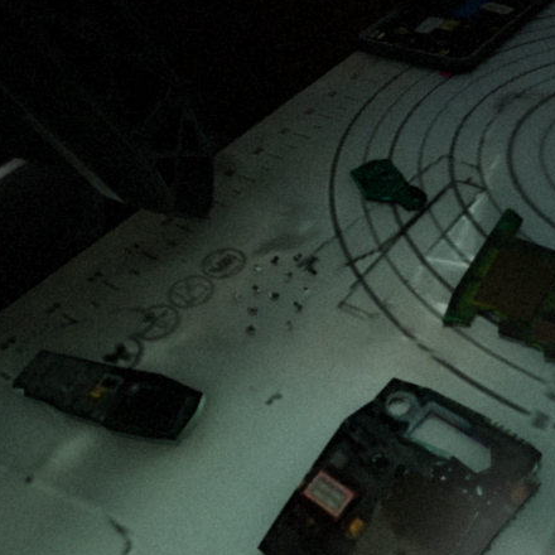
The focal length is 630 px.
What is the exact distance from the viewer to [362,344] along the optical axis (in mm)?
209

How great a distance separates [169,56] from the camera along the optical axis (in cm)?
13.2

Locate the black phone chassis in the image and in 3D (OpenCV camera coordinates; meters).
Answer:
(457, 6), at (0.110, -0.163, 0.383)

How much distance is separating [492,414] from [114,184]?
122 mm

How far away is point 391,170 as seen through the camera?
0.270m

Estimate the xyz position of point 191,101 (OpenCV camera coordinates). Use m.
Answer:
(-0.018, -0.037, 0.140)

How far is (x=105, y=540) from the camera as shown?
175 millimetres

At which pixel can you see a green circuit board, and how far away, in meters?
(392, 188), 0.263 meters

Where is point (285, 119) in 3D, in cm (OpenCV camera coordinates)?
(0.5, -7.9, 32.6)

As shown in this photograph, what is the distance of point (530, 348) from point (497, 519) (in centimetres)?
6.2

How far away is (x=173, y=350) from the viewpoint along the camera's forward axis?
0.733 feet

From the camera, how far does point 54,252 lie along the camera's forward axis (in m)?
0.373

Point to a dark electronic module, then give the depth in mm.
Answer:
(130, 394), 207 mm

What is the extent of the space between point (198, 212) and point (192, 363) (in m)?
0.074

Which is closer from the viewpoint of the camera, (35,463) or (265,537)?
(265,537)

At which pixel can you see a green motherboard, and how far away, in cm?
[524,273], 21.3 cm

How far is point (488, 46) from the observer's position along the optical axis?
1.087 feet

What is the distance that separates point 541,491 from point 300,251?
0.129m

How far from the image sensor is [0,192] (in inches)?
13.56

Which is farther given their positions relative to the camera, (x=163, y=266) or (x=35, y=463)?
(x=163, y=266)

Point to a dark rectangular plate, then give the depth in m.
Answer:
(362, 540), 0.156 m

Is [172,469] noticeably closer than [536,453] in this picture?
No
